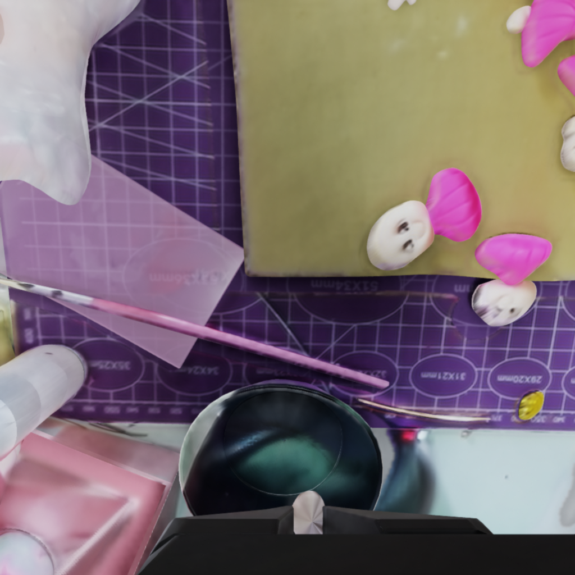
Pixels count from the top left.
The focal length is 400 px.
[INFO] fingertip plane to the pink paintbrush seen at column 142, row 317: 3.1 cm
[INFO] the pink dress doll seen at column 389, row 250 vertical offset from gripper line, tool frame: up by 9.7 cm
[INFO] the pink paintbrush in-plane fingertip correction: left by 6.8 cm; up by 7.1 cm
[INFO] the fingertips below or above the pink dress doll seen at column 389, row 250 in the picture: below
